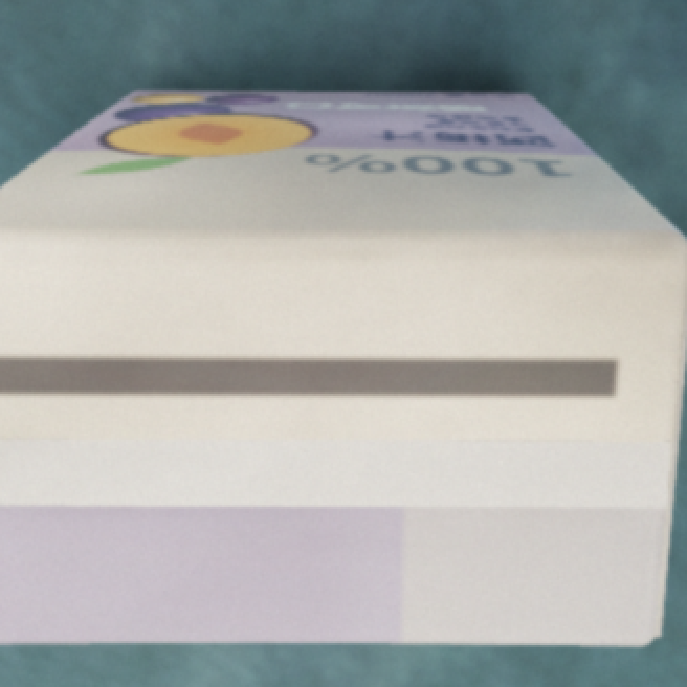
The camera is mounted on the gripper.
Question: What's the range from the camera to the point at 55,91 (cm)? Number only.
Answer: 17.3

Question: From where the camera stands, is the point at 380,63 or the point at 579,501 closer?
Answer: point at 579,501

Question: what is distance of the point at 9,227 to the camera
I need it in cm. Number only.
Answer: 9.3

